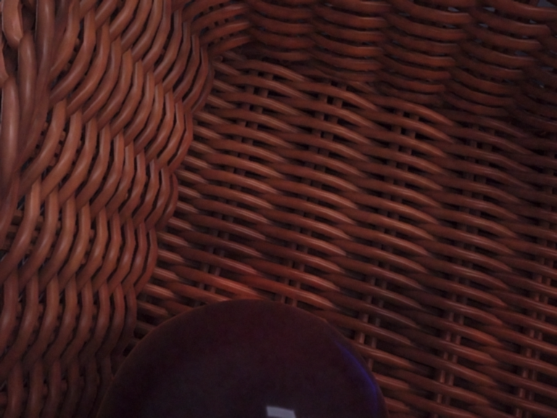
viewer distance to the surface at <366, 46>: 173 millimeters
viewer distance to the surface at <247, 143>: 179 millimeters
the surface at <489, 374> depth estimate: 165 millimeters
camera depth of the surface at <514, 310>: 172 millimeters
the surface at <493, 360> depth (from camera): 167 millimeters
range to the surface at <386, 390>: 164 millimeters
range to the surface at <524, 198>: 177 millimeters
